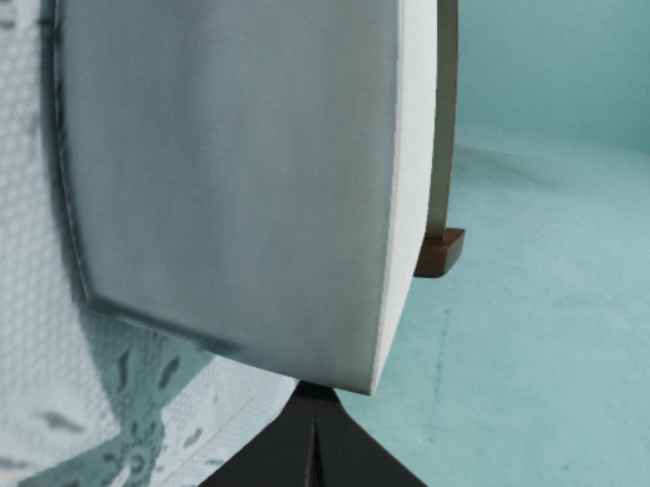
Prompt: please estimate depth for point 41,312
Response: 90 mm

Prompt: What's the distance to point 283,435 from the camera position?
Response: 64 mm

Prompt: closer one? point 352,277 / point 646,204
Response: Point 352,277

